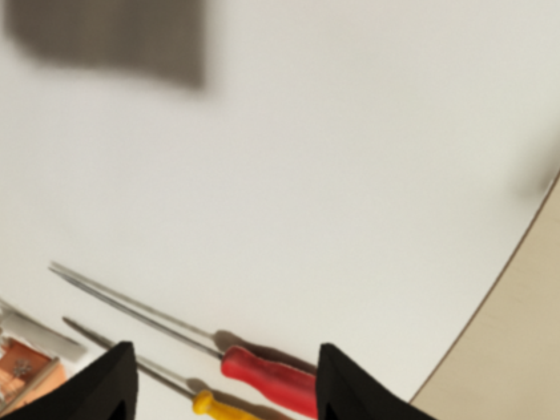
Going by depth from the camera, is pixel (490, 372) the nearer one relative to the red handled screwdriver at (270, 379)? No.
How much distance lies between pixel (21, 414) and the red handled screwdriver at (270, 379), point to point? 20.6 centimeters.
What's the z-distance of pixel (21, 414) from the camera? 6.3 centimeters.
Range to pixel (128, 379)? 10.1 centimeters.
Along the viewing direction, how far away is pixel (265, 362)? 26.6 centimeters.
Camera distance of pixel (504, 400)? 111.3 centimeters.
